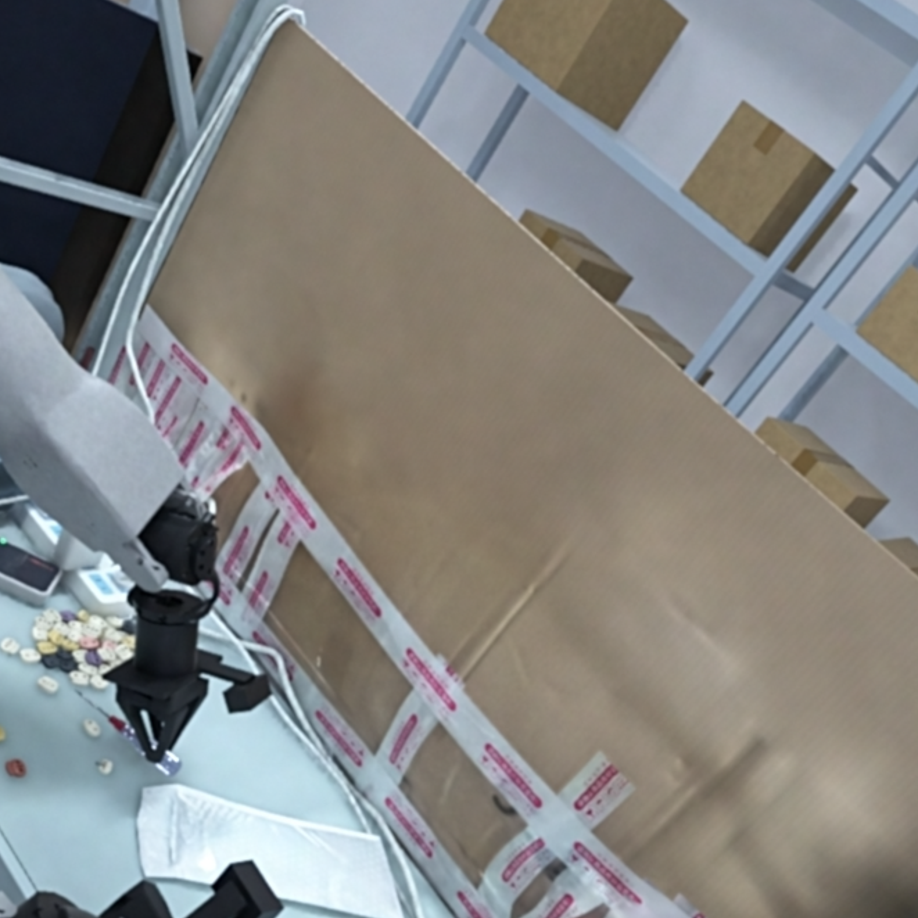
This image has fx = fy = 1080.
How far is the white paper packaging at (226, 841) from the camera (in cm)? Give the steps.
Physical span ≈ 26.8 cm
Opposite edges: (137, 825), (390, 873)
Span in pixels = √((390 - 137)² + (873 - 825)²) = 258 px
Distance = focal length · physical span / span in pixels = 1080 · 26.8 / 258 = 112.2 cm
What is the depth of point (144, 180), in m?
1.337
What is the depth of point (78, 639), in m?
1.149
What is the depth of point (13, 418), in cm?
85.5
